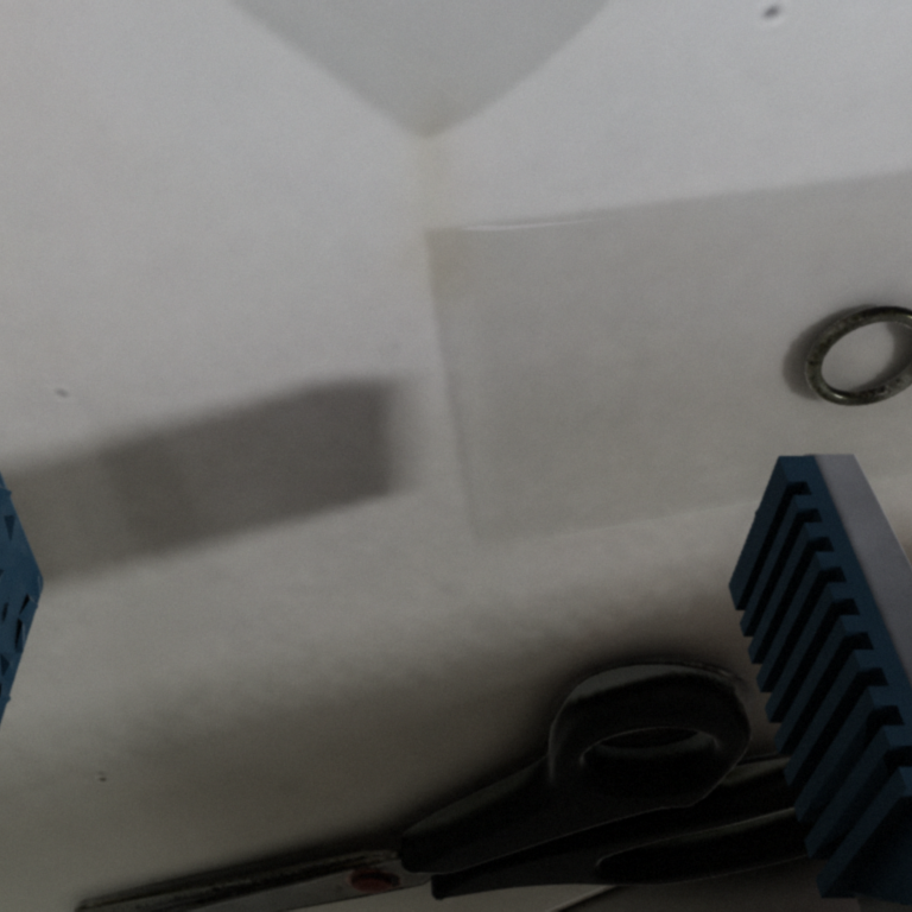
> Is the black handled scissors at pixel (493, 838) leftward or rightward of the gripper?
right
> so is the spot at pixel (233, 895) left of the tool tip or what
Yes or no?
yes
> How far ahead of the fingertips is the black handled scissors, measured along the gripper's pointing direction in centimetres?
approximately 1.9 cm
